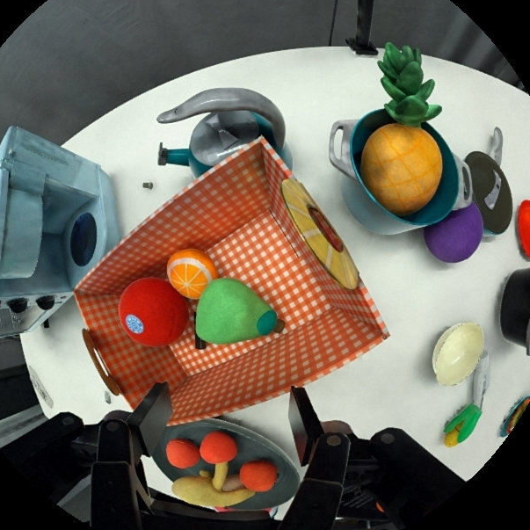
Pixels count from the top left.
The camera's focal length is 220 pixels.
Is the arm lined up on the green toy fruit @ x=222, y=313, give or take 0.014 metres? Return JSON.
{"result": false}

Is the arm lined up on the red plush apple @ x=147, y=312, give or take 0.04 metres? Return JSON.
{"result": false}

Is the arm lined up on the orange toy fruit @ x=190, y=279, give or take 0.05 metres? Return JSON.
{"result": false}

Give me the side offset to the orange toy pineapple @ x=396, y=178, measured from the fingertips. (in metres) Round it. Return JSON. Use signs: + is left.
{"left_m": -0.13}

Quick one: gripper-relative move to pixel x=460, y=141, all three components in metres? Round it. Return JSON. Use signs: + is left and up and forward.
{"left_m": -0.32, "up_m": 0.24, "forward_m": 0.08}

